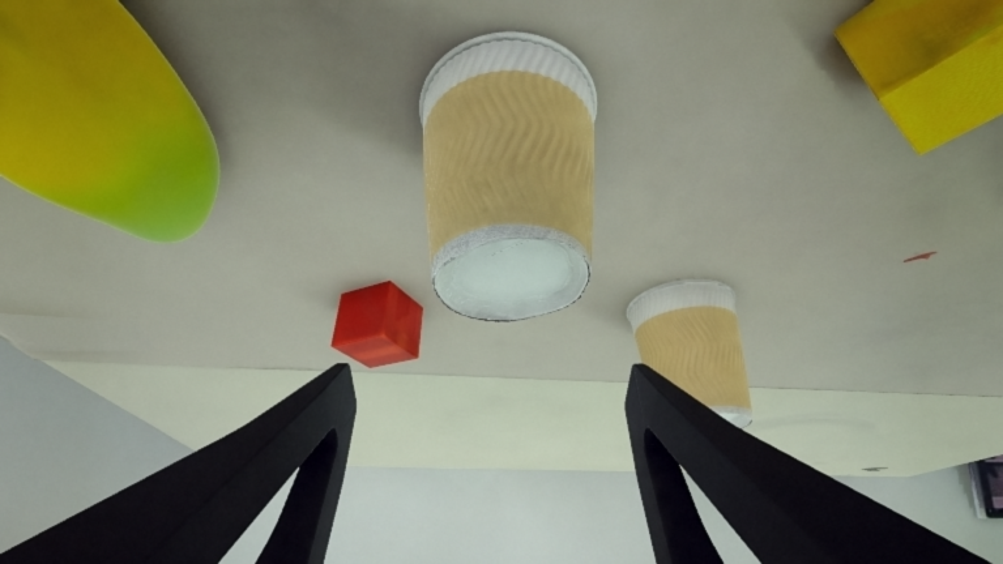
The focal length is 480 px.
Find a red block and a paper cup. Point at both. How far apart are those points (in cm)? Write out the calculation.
Red block: pixel (368, 311), depth: about 30.0 cm
Paper cup: pixel (477, 133), depth: about 15.2 cm
Gap in the image plane: about 9.9 cm
Depth gap = 30.0 - 15.2 = 14.8 cm
Straight-line distance = sqrt(gap in the image plane^2 + depth gap^2) = sqrt(9.9^2 + 14.8^2) = 17.8 cm
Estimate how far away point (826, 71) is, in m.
0.184
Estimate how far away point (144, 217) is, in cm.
17.9
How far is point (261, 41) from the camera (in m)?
0.173
